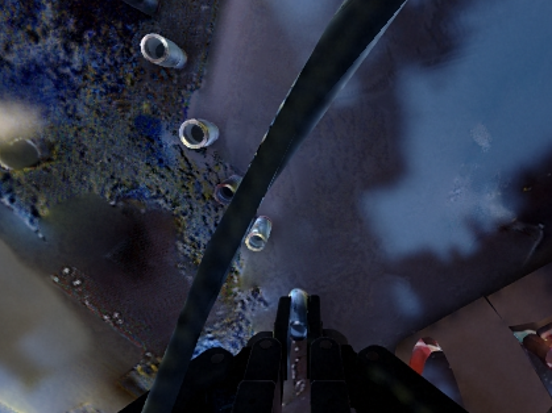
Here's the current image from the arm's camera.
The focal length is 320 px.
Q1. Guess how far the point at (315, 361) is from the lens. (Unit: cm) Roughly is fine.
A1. 12 centimeters

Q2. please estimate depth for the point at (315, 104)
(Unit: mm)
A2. 41 millimeters

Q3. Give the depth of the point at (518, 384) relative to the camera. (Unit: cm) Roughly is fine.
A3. 15 centimeters

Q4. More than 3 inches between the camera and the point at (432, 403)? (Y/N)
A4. Y

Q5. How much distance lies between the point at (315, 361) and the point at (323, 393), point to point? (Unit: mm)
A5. 19 millimeters

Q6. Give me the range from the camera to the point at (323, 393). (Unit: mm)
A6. 101 millimeters

